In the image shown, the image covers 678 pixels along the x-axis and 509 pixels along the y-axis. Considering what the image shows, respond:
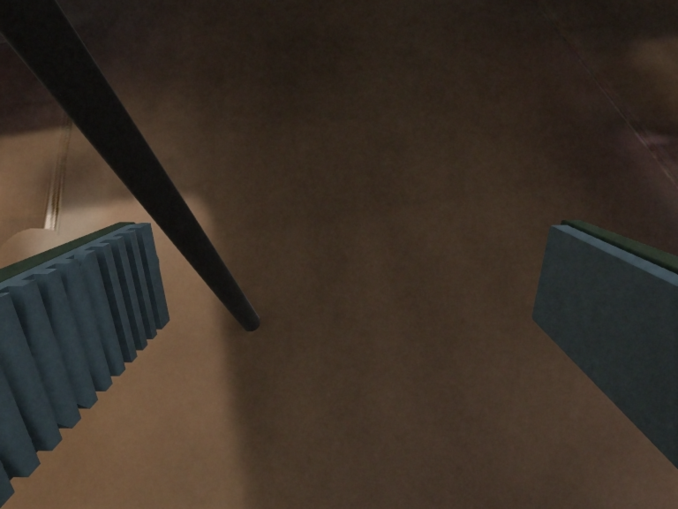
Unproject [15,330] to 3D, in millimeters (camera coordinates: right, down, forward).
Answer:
(-41, 10, 45)

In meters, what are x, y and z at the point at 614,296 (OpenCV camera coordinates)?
(0.044, 0.007, 0.056)

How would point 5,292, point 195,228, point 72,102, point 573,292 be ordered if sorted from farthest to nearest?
point 195,228 → point 72,102 → point 573,292 → point 5,292

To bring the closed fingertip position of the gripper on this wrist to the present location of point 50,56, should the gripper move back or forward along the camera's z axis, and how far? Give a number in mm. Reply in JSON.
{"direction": "forward", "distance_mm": 107}

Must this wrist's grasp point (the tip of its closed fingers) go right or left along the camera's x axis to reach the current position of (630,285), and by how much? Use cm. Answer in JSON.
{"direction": "right", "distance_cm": 4.2}

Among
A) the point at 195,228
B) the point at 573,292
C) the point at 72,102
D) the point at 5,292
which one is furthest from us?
the point at 195,228

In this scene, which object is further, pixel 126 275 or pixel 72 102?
pixel 72 102

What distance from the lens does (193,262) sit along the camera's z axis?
38.2 cm

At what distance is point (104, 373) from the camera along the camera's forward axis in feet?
0.201

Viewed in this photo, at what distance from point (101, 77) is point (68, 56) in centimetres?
2.2

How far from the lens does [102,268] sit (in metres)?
0.062

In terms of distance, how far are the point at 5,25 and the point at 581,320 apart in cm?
26.2

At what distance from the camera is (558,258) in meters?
0.071

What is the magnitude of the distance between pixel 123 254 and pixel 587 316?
86 mm

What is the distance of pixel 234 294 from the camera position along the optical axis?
0.473 meters

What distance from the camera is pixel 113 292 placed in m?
0.064

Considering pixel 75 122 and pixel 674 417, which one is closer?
pixel 674 417

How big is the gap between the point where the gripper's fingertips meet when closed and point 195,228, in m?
0.303

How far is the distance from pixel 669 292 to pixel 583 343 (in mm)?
20

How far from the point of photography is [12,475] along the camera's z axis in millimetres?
46

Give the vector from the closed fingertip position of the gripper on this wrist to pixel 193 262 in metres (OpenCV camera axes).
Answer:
(-0.158, 0.004, 0.301)

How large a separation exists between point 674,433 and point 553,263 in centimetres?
3.4

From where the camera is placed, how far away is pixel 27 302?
4.7 cm

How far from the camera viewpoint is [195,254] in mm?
367

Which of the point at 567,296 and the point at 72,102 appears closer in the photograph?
the point at 567,296

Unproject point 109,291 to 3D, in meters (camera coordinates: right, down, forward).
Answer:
(-0.041, 0.007, 0.064)
